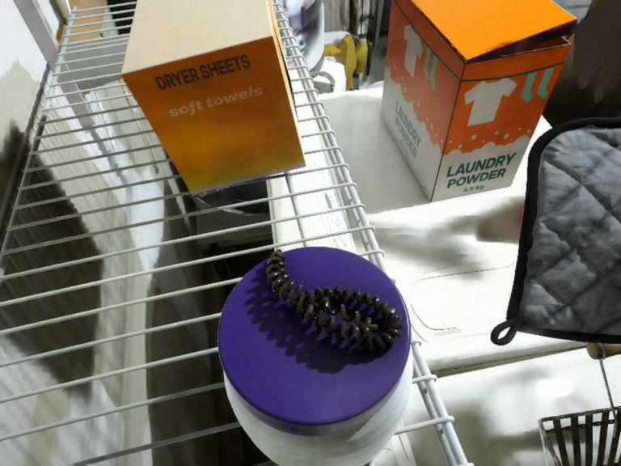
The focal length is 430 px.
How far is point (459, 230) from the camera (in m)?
0.73
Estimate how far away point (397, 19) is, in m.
0.76
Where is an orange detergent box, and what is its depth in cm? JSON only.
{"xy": [437, 79], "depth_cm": 65.4}
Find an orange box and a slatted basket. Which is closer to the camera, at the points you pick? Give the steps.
Orange box: pixel (209, 70), depth ≈ 28.9 cm
Slatted basket: pixel (610, 351), depth ≈ 45.1 cm
Comparison: 28.9 < 45.1
Closer to the camera: orange box
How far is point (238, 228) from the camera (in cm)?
35.1
